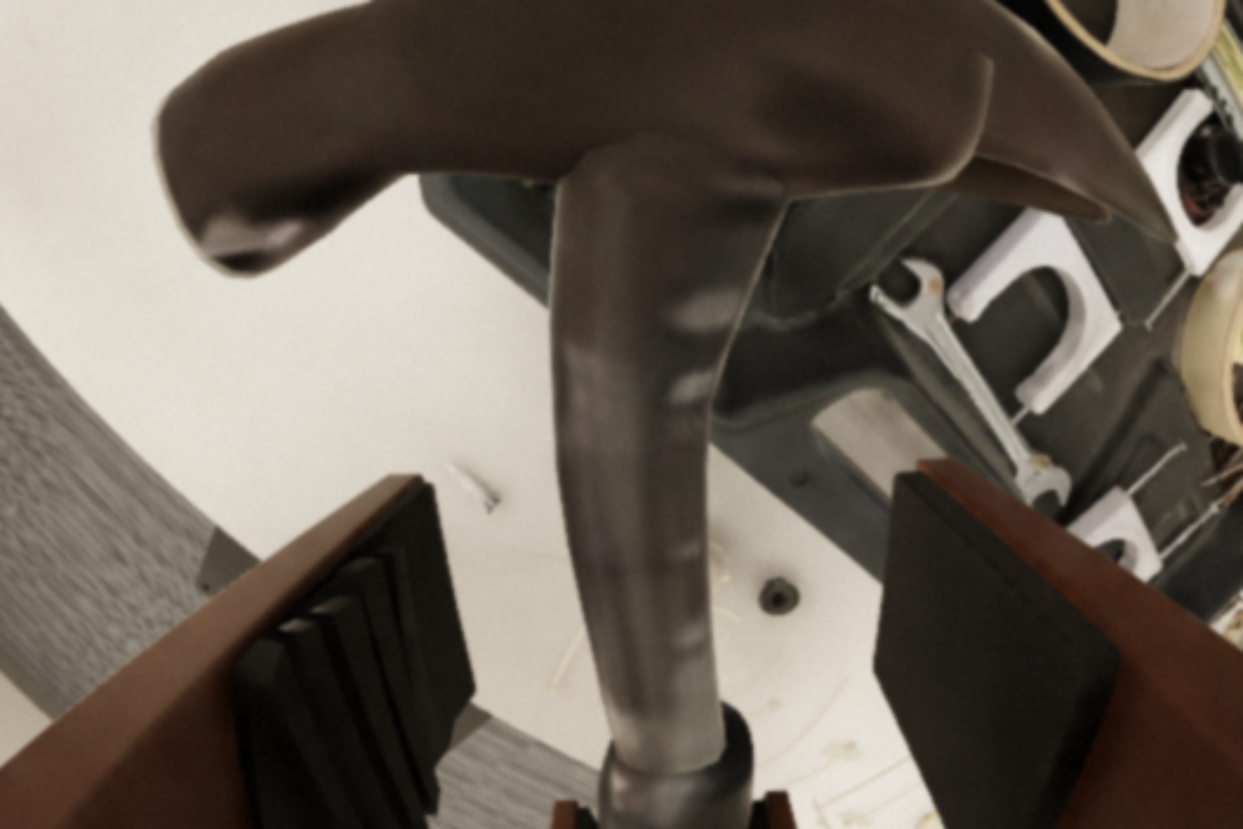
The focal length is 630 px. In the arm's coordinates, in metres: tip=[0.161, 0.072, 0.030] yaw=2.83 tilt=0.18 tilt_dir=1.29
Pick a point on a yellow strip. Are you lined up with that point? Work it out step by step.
Yellow strip: at (1234, 74)
Where the gripper would land: (671, 566)
Offset right in the picture ≈ 0.213 m
Offset up in the picture ≈ 0.098 m
Picture right, in the arm's axes = (cos(yaw), sin(yaw)) = (cos(2.83), sin(2.83)) = (-0.952, 0.307)
Picture up, in the arm's axes = (-sin(yaw), cos(yaw)) = (-0.307, -0.952)
Move = offset right × picture right + offset up × picture up = 0.213 × (-0.952, 0.307) + 0.098 × (-0.307, -0.952) = (-0.233, -0.028) m
Goal = tip + move = (0.161, 0.072) + (-0.233, -0.028) = (-0.072, 0.044) m
Length of the move = √((-0.233)² + (-0.028)²) = 0.235 m
Lined up (within 0.02 m)? 0.235 ≥ 0.02, so no
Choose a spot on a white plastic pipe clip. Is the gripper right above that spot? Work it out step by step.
White plastic pipe clip: at (1168, 144)
Where the gripper would land: (671, 566)
Offset right in the picture ≈ 0.180 m
Offset up in the picture ≈ 0.063 m
Picture right, in the arm's axes = (cos(yaw), sin(yaw)) = (cos(2.83), sin(2.83)) = (-0.952, 0.307)
Picture up, in the arm's axes = (-sin(yaw), cos(yaw)) = (-0.307, -0.952)
Move = offset right × picture right + offset up × picture up = 0.180 × (-0.952, 0.307) + 0.063 × (-0.307, -0.952) = (-0.191, -0.005) m
Goal = tip + move = (0.161, 0.072) + (-0.191, -0.005) = (-0.030, 0.067) m
Length of the move = √((-0.191)² + (-0.005)²) = 0.191 m
Lined up (within 0.02 m)? 0.191 ≥ 0.02, so no
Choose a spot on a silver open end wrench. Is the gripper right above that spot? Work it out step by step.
Silver open end wrench: at (928, 309)
Where the gripper would land: (671, 566)
Offset right in the picture ≈ 0.083 m
Offset up in the picture ≈ -0.002 m
Picture right, in the arm's axes = (cos(yaw), sin(yaw)) = (cos(2.83), sin(2.83)) = (-0.952, 0.307)
Picture up, in the arm's axes = (-sin(yaw), cos(yaw)) = (-0.307, -0.952)
Move = offset right × picture right + offset up × picture up = 0.083 × (-0.952, 0.307) + (-0.002) × (-0.307, -0.952) = (-0.078, 0.027) m
Goal = tip + move = (0.161, 0.072) + (-0.078, 0.027) = (0.083, 0.099) m
Length of the move = √((-0.078)² + 0.027²) = 0.083 m
Lined up (within 0.02 m)? 0.083 ≥ 0.02, so no
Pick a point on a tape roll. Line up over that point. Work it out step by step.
Tape roll: at (1215, 401)
Where the gripper would land: (671, 566)
Offset right in the picture ≈ 0.219 m
Offset up in the picture ≈ -0.031 m, after correcting for the viewing angle (in raw pixels, the point is above the landing spot)
Picture right, in the arm's axes = (cos(yaw), sin(yaw)) = (cos(2.83), sin(2.83)) = (-0.952, 0.307)
Picture up, in the arm's axes = (-sin(yaw), cos(yaw)) = (-0.307, -0.952)
Move = offset right × picture right + offset up × picture up = 0.219 × (-0.952, 0.307) + (-0.031) × (-0.307, -0.952) = (-0.199, 0.097) m
Goal = tip + move = (0.161, 0.072) + (-0.199, 0.097) = (-0.038, 0.169) m
Length of the move = √((-0.199)² + 0.097²) = 0.221 m
Lined up before the move (within 0.02 m)? 0.221 ≥ 0.02, so no
